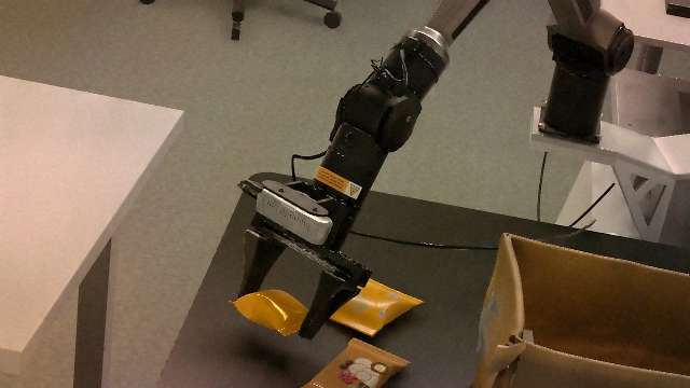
| deeper object, pixel (470,237) vs pixel (671,320) | pixel (470,237) |
| pixel (624,75) vs pixel (177,298) farther | pixel (177,298) |
| deeper object, pixel (137,279) vs pixel (437,230) | pixel (137,279) |
